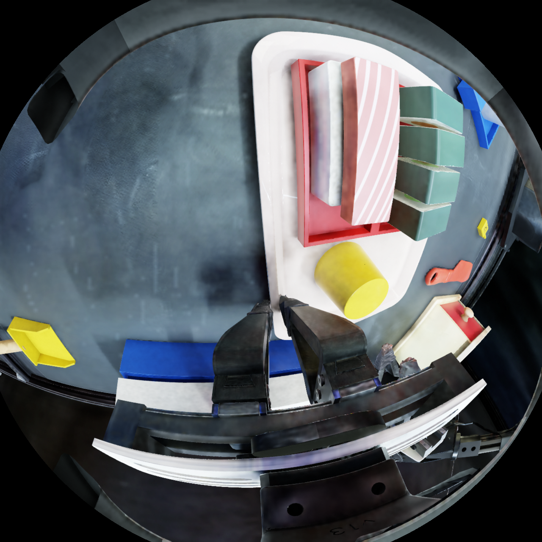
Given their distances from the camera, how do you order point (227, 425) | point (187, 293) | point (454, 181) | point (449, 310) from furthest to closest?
point (449, 310)
point (187, 293)
point (454, 181)
point (227, 425)

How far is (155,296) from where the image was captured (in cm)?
12.9

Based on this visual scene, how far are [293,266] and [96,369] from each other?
0.26m

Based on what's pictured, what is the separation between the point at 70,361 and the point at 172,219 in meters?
0.23

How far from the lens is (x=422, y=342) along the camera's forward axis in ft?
0.87

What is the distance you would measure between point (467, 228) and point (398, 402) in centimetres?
27.6

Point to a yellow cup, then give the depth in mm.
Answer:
(358,280), 114 mm

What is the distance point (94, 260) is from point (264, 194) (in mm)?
118

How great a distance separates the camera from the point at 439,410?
34 millimetres

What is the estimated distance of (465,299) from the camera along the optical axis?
29.4 cm

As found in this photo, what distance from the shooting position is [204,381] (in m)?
0.14

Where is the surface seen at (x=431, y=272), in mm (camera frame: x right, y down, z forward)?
(196, 2, 196)

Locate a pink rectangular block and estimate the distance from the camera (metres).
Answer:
(369, 133), 0.062 metres

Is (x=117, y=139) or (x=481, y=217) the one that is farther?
(x=481, y=217)

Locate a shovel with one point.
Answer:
(52, 343)

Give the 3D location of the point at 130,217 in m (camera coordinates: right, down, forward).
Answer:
(-0.079, -0.031, 0.094)

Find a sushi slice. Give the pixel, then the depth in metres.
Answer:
[452, 150], 0.065 metres

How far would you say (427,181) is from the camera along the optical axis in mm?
77

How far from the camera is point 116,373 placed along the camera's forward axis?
175 mm

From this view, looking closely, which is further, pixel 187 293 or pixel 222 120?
pixel 187 293

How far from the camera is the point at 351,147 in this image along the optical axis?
68mm
